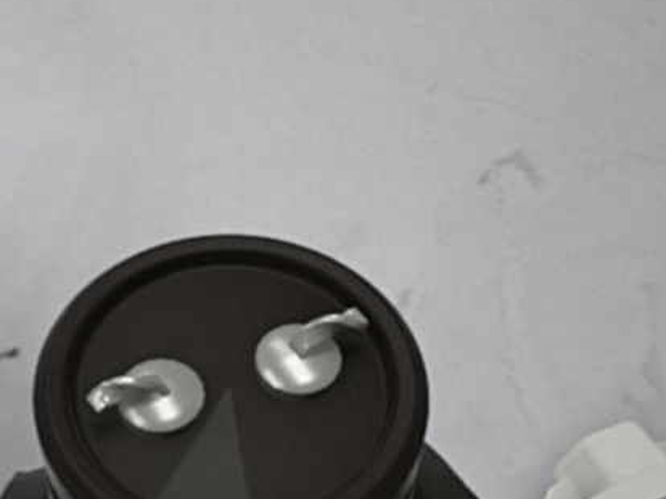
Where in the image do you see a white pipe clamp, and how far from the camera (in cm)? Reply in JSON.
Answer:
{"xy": [653, 496], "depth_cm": 21.5}

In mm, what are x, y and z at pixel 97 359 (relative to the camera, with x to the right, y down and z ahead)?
(-17, 8, 90)

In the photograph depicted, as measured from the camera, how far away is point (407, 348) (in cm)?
9.1

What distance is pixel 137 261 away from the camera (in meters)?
0.09

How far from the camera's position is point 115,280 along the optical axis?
0.305 feet

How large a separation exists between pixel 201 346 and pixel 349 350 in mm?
11

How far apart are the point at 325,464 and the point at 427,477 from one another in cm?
2.8

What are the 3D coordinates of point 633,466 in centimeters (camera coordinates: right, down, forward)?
(5.1, 3.7, 22.0)

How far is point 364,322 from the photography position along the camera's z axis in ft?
0.29

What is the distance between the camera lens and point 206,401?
8.8 centimetres

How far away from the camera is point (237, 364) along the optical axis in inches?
3.56

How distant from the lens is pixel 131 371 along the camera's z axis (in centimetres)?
8.8

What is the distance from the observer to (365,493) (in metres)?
0.08
